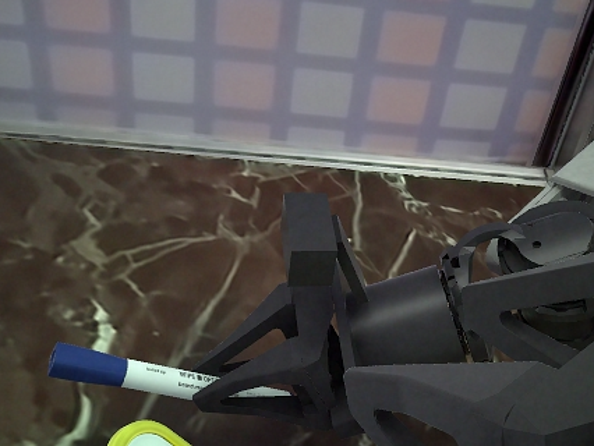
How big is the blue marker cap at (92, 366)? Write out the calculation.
Actual size ≈ 4.1 cm
Edge pixels: (50, 358), (125, 373)
Apparent size = √((125 - 50)² + (373 - 358)²) = 76 px
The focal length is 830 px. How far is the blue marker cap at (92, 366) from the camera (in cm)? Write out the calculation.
Distance = focal length · actual size / apparent size = 830 · 4.1 / 76 = 44.8 cm
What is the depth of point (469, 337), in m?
0.437
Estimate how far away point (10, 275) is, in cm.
61.7
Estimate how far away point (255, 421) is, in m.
0.547
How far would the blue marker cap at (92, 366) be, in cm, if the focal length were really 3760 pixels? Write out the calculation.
Distance = focal length · actual size / apparent size = 3760 · 4.1 / 76 = 202.8 cm
